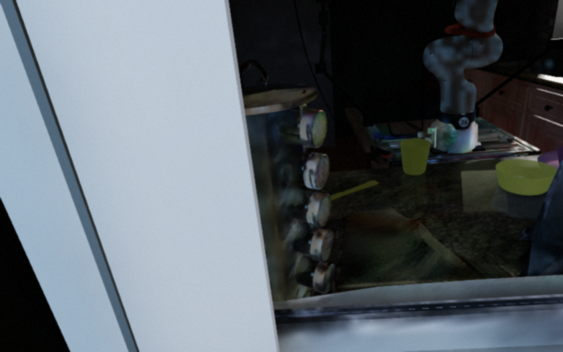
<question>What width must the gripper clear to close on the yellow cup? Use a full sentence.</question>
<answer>A gripper closing on the yellow cup needs an opening of about 6.5 cm.</answer>
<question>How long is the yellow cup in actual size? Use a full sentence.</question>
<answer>Measured end to end, the yellow cup is approximately 10.5 cm.</answer>
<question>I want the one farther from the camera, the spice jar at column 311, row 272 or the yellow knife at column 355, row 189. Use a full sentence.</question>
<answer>When the spice jar at column 311, row 272 and the yellow knife at column 355, row 189 are compared by camera distance, the farther is the yellow knife.</answer>
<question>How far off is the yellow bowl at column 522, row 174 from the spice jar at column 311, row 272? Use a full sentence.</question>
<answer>Going straight from the spice jar at column 311, row 272 to the yellow bowl at column 522, row 174 covers 67.1 cm.</answer>
